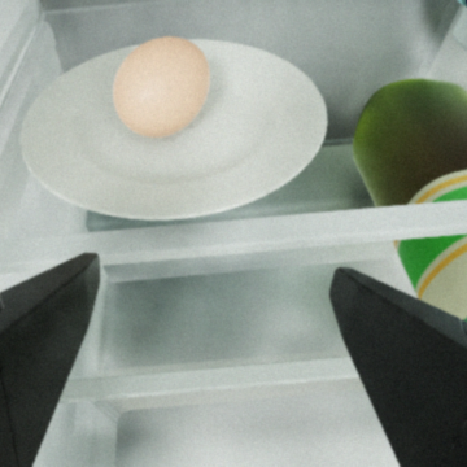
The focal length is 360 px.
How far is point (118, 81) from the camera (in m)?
0.164
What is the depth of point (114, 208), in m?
0.146
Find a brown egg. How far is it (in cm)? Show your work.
Location: (142, 83)
Opposite edges: (124, 123), (199, 48)
Apparent size = √((199 − 124)² + (123 − 48)²) = 106 px
Real size ≈ 5.1 cm
Depth = focal length × real size / apparent size = 360 × 5.1 / 106 = 17.3 cm
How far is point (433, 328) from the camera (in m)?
0.071
